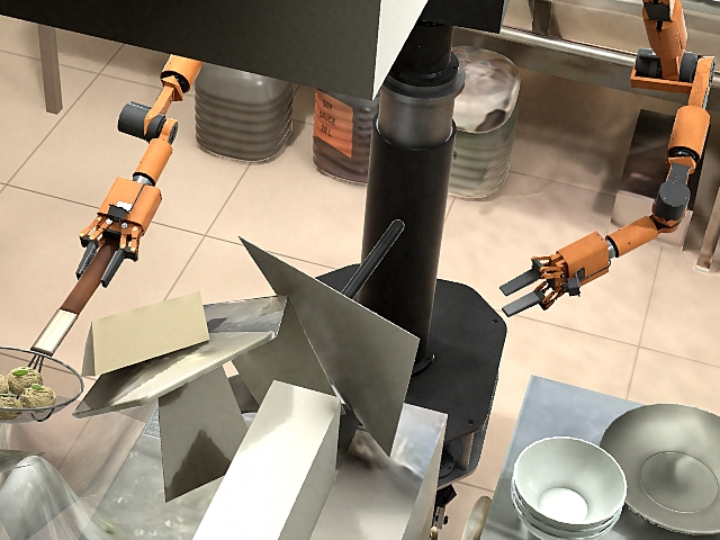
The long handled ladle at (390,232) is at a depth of 2.58 m.
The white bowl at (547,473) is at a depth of 2.17 m.
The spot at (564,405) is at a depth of 2.37 m.
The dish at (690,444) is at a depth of 2.30 m.
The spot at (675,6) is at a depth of 2.37 m.
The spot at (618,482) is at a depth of 2.13 m.
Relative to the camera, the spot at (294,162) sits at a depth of 4.12 m.
